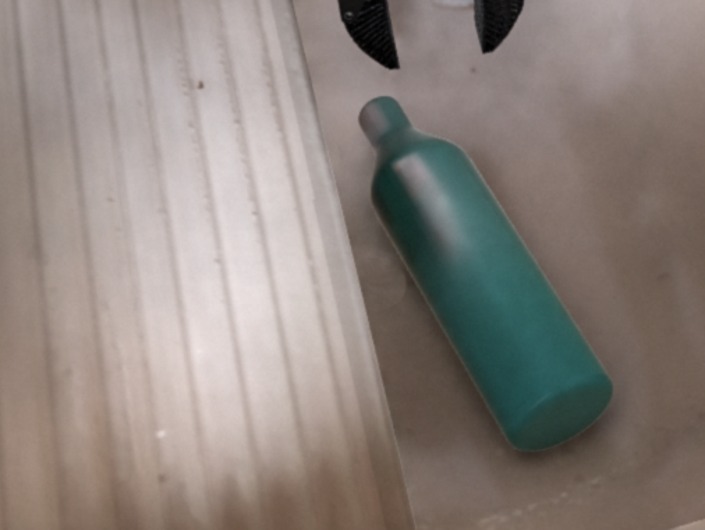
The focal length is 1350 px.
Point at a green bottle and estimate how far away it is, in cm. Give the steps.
Location: (442, 223)
Endpoints: (424, 298), (521, 238)
Span in the image = sqrt((521 - 424)^2 + (298 - 238)^2) = 114 px
Physical span ≈ 6.2 cm
Distance = focal length * physical span / span in the image = 1350 * 6.2 / 114 = 73.4 cm
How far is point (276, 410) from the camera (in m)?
0.54
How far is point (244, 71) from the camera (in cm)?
62.5
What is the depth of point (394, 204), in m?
0.76
